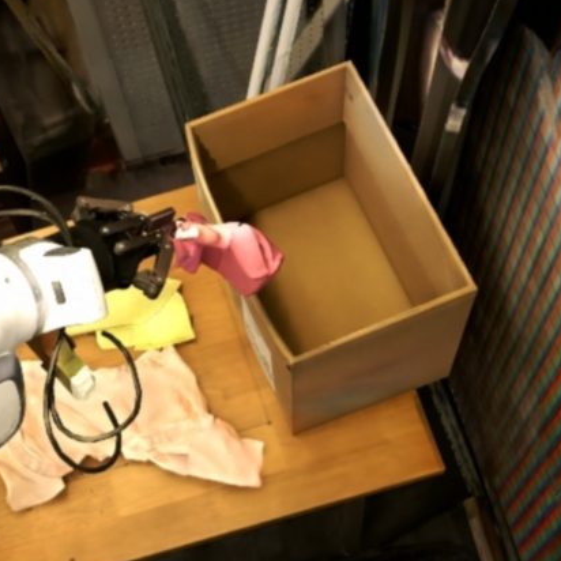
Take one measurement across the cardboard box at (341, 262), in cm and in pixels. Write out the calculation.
Actual size ≈ 48.8 cm
Edge pixels: (268, 92), (398, 395)
Apparent size = √((398 − 268)² + (395 − 92)²) = 330 px
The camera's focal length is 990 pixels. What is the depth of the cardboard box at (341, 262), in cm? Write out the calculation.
Distance from the camera = focal length × actual size ÷ apparent size = 990 × 48.8 ÷ 330 = 146.4 cm
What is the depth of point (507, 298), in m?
1.79
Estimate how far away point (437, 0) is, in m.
1.50
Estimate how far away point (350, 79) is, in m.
1.43
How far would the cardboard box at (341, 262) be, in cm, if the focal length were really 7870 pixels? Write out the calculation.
Distance from the camera = focal length × actual size ÷ apparent size = 7870 × 48.8 ÷ 330 = 1163.8 cm
